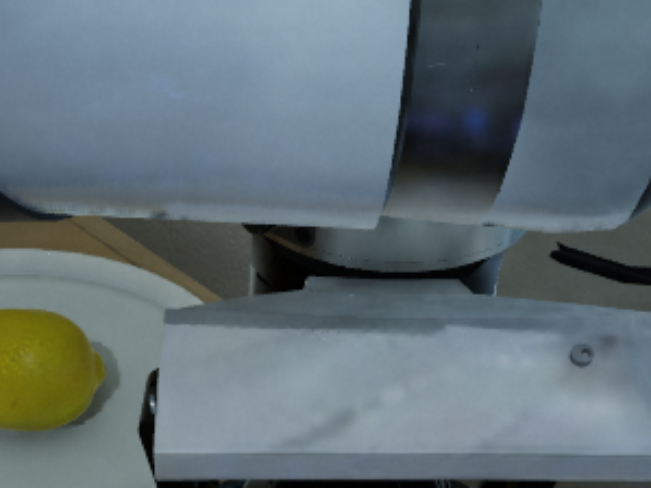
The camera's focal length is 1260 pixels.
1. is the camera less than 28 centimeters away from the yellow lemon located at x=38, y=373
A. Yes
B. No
B.
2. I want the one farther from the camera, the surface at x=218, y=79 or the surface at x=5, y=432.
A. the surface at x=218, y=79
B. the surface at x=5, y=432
B.
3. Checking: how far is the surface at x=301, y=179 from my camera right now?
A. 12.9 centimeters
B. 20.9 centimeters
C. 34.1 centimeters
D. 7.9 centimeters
B.
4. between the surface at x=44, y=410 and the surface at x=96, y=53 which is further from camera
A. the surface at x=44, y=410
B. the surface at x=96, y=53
A.
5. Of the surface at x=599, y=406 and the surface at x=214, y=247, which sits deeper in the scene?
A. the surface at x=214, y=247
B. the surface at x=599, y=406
A.
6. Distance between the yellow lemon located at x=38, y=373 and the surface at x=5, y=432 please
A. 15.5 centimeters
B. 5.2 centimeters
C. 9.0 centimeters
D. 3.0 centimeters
B.
